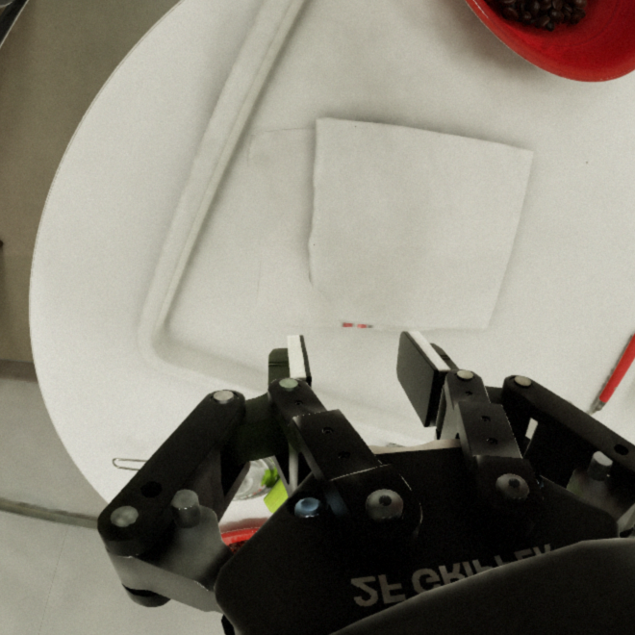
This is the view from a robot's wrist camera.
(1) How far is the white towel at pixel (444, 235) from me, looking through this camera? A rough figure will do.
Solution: Approx. 26 centimetres
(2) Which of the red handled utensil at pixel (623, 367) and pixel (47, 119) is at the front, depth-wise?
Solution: The red handled utensil at pixel (623, 367)
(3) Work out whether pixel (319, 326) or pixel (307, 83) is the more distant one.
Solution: Pixel (319, 326)
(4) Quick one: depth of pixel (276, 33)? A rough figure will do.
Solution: Approx. 18 centimetres
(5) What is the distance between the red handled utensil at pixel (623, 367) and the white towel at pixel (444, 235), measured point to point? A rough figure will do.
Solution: Approx. 27 centimetres
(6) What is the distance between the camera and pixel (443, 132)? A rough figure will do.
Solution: Approx. 24 centimetres
